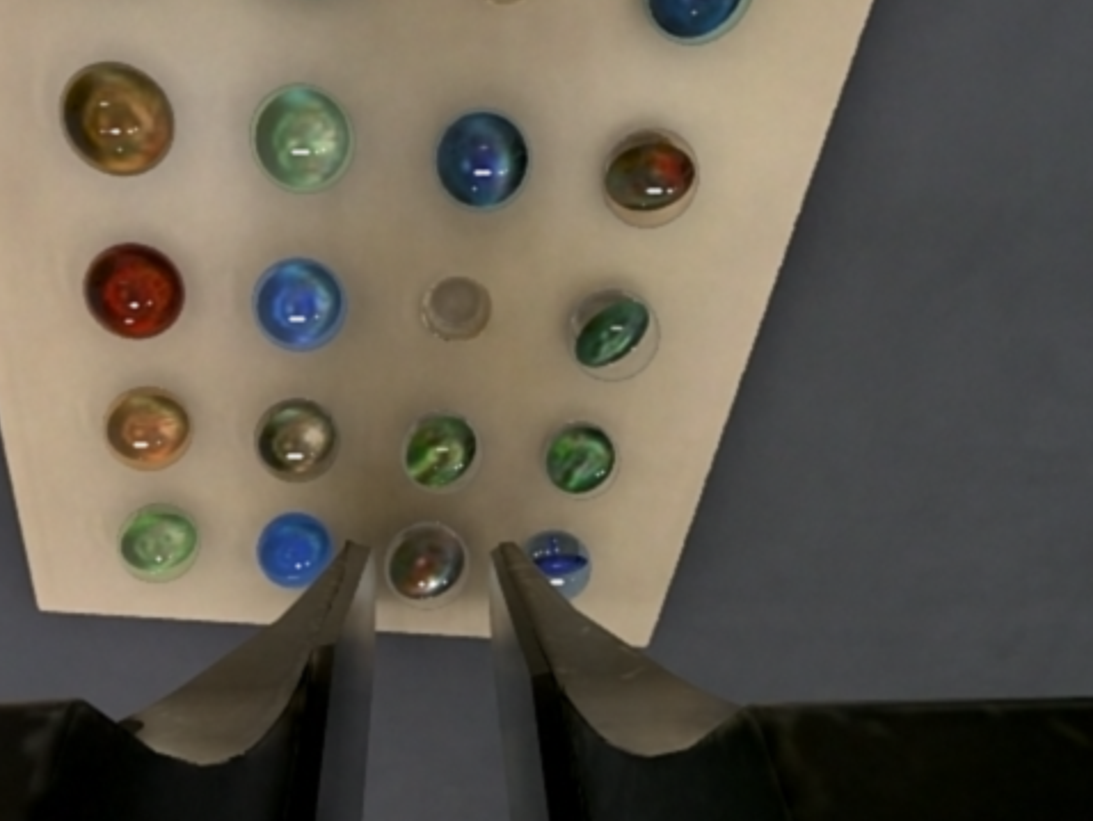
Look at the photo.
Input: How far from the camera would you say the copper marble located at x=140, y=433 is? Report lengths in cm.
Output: 12.8 cm
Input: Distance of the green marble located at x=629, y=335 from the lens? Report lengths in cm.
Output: 12.1 cm
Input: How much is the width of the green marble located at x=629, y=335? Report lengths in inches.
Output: 0.5 in
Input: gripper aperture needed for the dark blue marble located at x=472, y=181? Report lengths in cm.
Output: 1.3 cm
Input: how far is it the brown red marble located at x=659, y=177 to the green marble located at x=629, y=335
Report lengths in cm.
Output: 2.3 cm
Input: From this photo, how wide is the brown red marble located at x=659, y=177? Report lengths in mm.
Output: 13 mm
